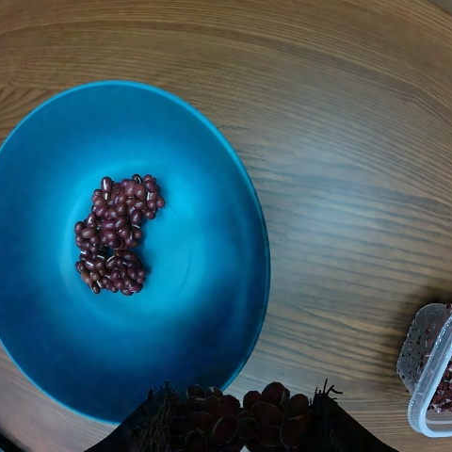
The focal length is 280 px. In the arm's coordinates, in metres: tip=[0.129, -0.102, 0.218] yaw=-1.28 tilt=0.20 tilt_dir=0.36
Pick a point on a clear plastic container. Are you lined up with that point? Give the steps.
Clear plastic container: at (435, 318)
Going straight down, the gripper lands at: (247, 302)
Error right in the picture ≈ 0.147 m
Error up in the picture ≈ -0.013 m
Picture right, in the arm's axes = (cos(yaw), sin(yaw)) = (cos(-1.28), sin(-1.28)) = (0.287, -0.958)
Picture up, in the arm's axes = (-sin(yaw), cos(yaw)) = (0.958, 0.287)
Move = error right × picture right + error up × picture up = 0.147 × (0.287, -0.958) + (-0.013) × (0.958, 0.287) = (0.030, -0.145) m
Goal = tip + move = (0.129, -0.102) + (0.030, -0.145) = (0.159, -0.247) m
Length of the move = √(0.030² + (-0.145)²) = 0.148 m
Lined up (within 0.02 m)? 0.148 ≥ 0.02, so no
